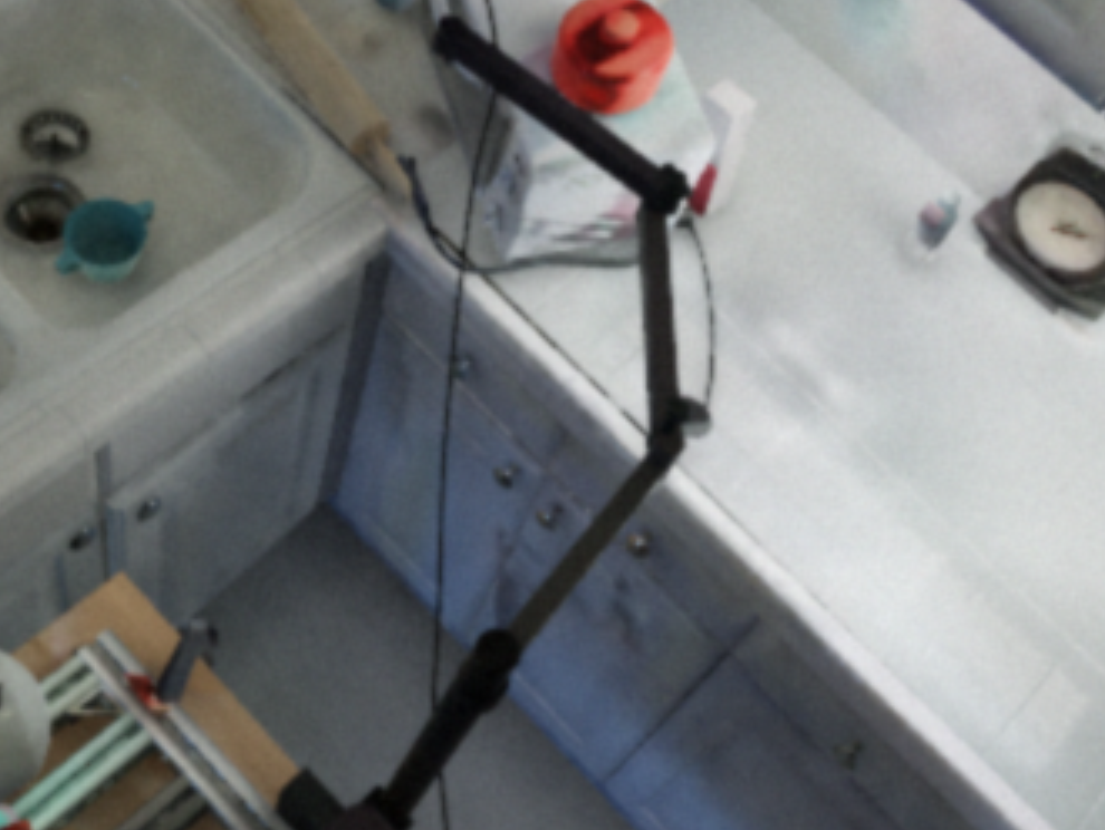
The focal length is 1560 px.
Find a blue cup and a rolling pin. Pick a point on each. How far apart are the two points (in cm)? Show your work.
Blue cup: at (98, 249), depth ≈ 190.4 cm
Rolling pin: at (289, 41), depth ≈ 181.8 cm
Gap in the image plane ≈ 34.4 cm
Depth gap = 190.4 − 181.8 = 8.6 cm
Distance = √(gap in the image plane² + depth gap²) = √(34.4² + 8.6²) = 35.5 cm
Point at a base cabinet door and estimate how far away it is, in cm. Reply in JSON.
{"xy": [761, 781], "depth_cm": 192.9}
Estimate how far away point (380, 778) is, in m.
2.36
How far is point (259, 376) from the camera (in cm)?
183.7
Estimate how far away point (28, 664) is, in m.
1.46
